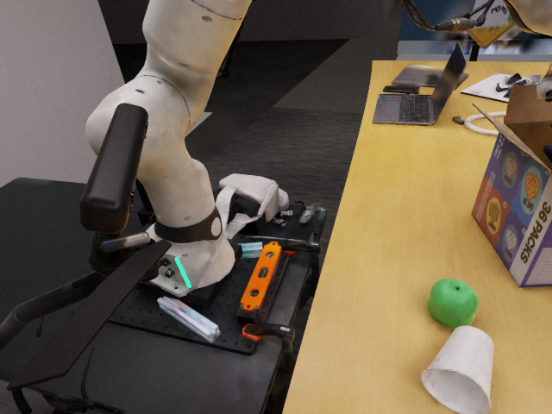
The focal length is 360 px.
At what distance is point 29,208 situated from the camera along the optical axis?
1.130 m

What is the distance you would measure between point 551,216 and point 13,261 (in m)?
1.191

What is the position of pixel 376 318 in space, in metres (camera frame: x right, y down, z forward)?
(0.187, 0.208, 0.664)

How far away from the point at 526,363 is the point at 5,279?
1.108 metres

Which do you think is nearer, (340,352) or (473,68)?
(340,352)

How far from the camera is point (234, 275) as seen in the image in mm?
792

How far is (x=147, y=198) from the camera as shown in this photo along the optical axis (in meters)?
0.950

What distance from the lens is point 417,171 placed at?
3.507ft

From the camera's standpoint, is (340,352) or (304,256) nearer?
(340,352)

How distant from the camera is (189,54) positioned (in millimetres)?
443

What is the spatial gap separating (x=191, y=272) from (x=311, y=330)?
249 mm

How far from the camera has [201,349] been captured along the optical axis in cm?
66.4

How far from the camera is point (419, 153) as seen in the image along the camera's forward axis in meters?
1.157

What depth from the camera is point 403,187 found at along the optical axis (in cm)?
100.5

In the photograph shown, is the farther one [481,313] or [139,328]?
[139,328]

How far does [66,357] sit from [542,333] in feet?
2.334

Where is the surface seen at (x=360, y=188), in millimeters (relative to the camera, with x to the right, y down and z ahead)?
(240, -53, 1021)
